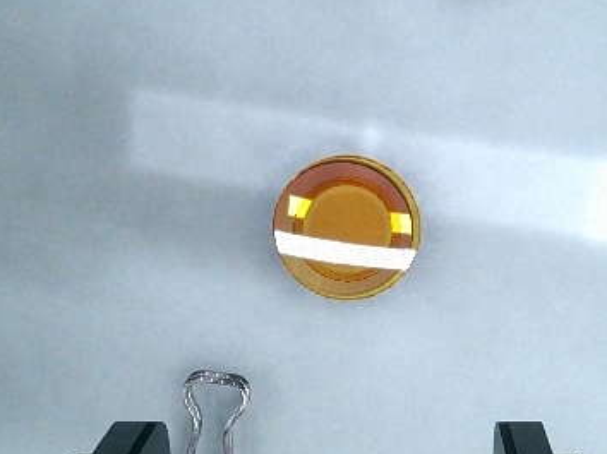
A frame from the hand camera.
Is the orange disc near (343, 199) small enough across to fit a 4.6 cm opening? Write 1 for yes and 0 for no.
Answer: 1
